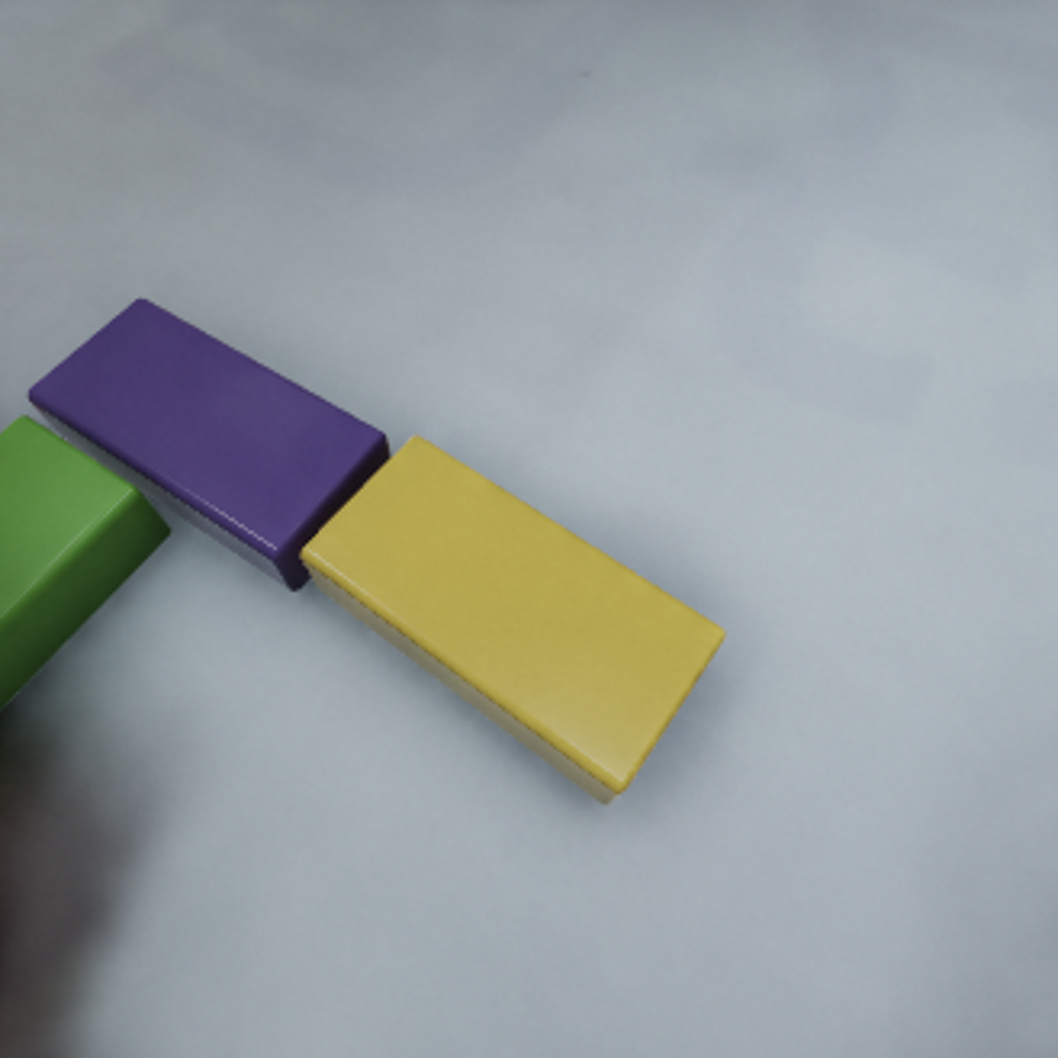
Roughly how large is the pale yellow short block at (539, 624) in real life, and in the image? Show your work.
Real span ≈ 6.0 cm
Edges: (360, 489), (671, 723)
Span in the image = √((671 - 360)² + (723 - 489)²) = 389 px
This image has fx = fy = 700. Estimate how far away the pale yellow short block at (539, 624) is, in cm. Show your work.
Distance from the camera = focal length · real span / span in the image = 700 · 6.0 / 389 = 10.8 cm
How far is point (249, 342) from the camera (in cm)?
15.0
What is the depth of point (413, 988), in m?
0.097
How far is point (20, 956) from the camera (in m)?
0.100
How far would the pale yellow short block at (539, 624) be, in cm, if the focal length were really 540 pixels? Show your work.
Distance from the camera = focal length · real span / span in the image = 540 · 6.0 / 389 = 8.3 cm
